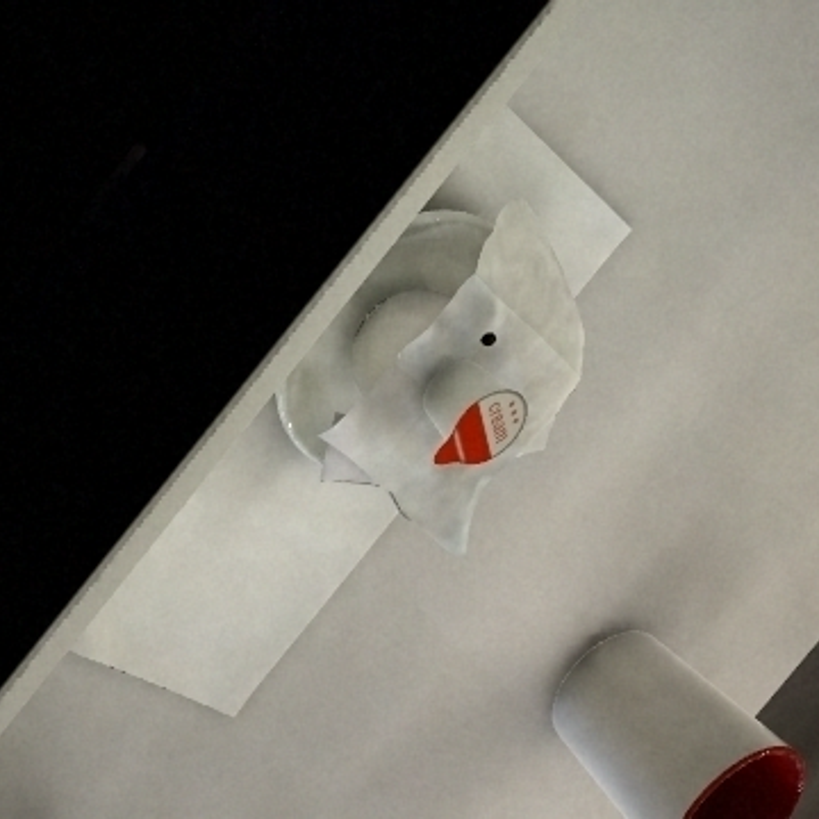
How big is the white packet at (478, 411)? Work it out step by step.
Real size ≈ 4.0 cm
Endpoints: (425, 411), (527, 411)
Size in pixels = 527 − 425 = 102 px
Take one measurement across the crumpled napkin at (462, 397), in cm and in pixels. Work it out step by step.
Real size ≈ 11.8 cm
Endpoints: (391, 498), (559, 262)
Size in pixels = √((559 − 391)² + (498 − 262)²) = 290 px
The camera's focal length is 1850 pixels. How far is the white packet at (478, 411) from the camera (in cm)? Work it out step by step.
Distance from the camera = focal length × real size / size in pixels = 1850 × 4.0 / 102 = 72.5 cm
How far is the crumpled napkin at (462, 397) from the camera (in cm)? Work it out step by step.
Distance from the camera = focal length × real size / size in pixels = 1850 × 11.8 / 290 = 75.3 cm
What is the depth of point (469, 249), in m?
0.75
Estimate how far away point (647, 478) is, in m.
0.93
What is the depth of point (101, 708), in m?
0.79
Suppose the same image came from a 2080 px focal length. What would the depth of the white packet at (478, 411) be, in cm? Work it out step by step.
Distance from the camera = focal length × real size / size in pixels = 2080 × 4.0 / 102 = 81.6 cm
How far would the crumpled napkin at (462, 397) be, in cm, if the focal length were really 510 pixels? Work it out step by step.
Distance from the camera = focal length × real size / size in pixels = 510 × 11.8 / 290 = 20.8 cm
